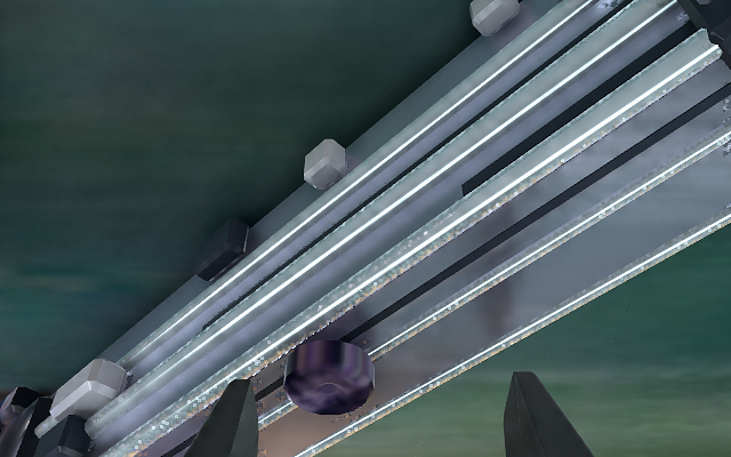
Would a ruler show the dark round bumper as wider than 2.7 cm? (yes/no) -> no
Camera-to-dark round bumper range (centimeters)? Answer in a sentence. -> The distance between the lens and the dark round bumper is 12 cm.
